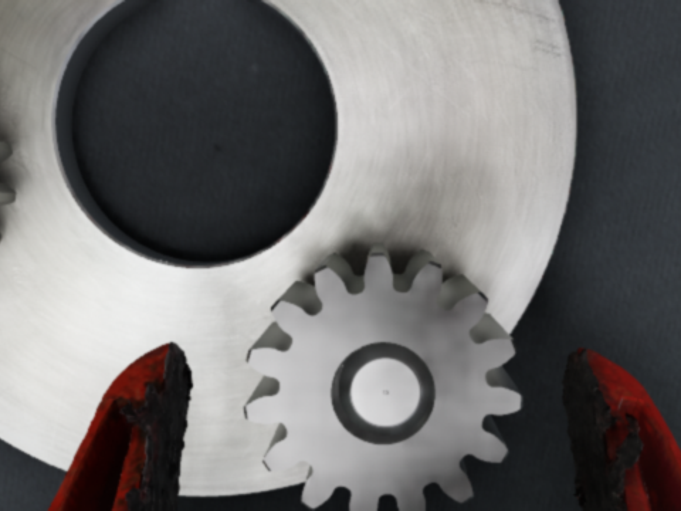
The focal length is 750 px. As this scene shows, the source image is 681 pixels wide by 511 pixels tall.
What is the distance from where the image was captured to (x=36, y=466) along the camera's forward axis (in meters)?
0.151

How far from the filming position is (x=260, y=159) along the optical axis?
0.143 meters

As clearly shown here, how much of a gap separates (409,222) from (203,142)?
0.139 feet

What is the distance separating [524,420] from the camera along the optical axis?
0.475 ft

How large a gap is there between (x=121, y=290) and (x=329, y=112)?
0.051 m

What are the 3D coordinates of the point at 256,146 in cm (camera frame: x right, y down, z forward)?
(-1.6, -2.1, 14.3)

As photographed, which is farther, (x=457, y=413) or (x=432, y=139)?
(x=432, y=139)

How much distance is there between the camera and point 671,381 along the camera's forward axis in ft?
0.468

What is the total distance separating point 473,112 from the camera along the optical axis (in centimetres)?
13.2

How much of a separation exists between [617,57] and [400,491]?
8.9 centimetres

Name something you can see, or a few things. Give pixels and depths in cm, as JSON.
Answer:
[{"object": "silver planetary gear", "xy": [413, 457], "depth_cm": 11.2}]

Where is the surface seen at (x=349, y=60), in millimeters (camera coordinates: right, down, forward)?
(2, -35, 133)

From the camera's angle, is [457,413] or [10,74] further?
[10,74]

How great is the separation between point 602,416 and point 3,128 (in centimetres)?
11.2

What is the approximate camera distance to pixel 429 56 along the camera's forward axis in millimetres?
132

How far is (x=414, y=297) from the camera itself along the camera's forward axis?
0.110 meters

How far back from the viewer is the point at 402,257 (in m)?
0.135
